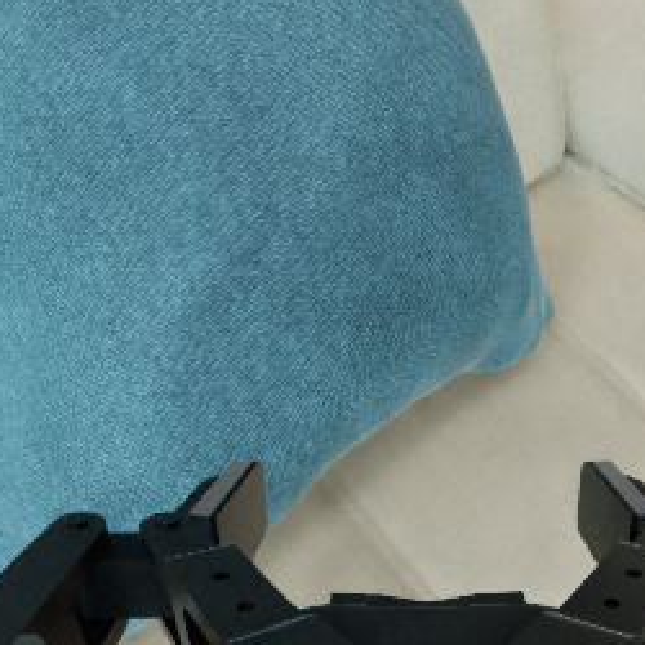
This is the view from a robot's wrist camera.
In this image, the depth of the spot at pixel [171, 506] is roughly 20.3 centimeters.
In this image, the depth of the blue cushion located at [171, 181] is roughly 18.7 centimeters.
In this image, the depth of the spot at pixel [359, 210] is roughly 20.3 centimeters.
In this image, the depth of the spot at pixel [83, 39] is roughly 16.8 centimeters.
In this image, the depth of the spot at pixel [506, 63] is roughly 41.5 centimeters.
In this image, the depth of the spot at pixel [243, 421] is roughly 20.5 centimeters.
